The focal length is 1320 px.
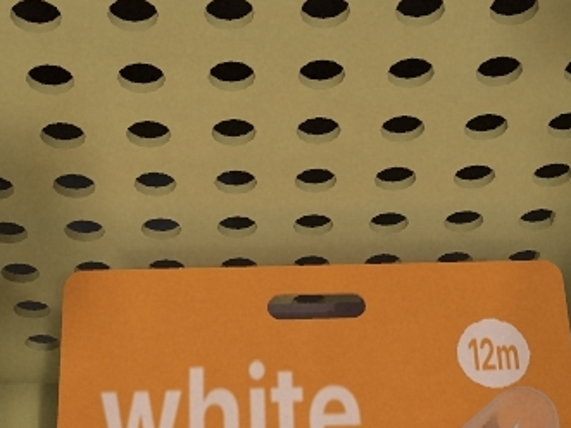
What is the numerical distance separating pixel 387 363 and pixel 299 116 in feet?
0.17

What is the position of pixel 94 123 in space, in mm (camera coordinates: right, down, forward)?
(-35, -16, 242)

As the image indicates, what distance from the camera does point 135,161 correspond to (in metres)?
0.25

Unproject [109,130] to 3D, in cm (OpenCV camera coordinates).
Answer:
(-3.2, -1.5, 24.4)

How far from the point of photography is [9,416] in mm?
326

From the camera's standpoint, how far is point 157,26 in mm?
220

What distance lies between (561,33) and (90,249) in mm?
110

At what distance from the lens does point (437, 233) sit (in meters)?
0.28

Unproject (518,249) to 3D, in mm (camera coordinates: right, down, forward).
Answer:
(50, 8, 285)

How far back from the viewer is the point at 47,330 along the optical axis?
30.8 centimetres

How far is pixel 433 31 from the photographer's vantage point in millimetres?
224

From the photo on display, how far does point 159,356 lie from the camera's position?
10.06 inches

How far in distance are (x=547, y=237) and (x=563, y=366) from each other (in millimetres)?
35

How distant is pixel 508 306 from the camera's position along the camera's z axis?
0.858 feet

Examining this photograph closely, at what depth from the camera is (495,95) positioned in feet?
0.78
